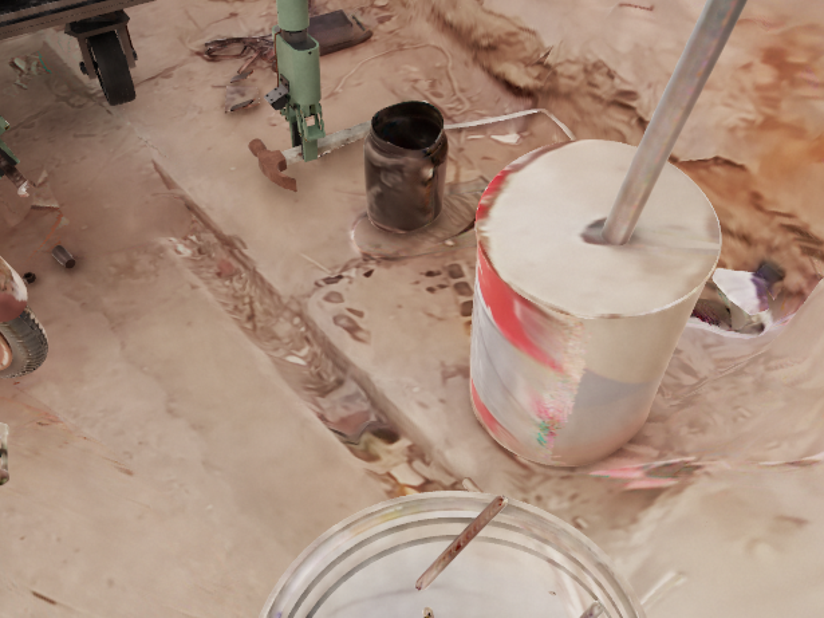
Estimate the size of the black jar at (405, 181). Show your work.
Actual span ≈ 20.1 cm
Edges: (405, 102), (405, 233)
Apparent span = 233 - 102 = 131 px
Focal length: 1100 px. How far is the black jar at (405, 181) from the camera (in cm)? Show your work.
Distance = focal length * actual span / apparent span = 1100 * 20.1 / 131 = 168.8 cm
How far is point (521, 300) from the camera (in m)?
1.20
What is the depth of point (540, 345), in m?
1.23
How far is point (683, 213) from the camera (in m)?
1.26
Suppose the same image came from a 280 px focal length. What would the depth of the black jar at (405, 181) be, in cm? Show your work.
Distance = focal length * actual span / apparent span = 280 * 20.1 / 131 = 43.0 cm
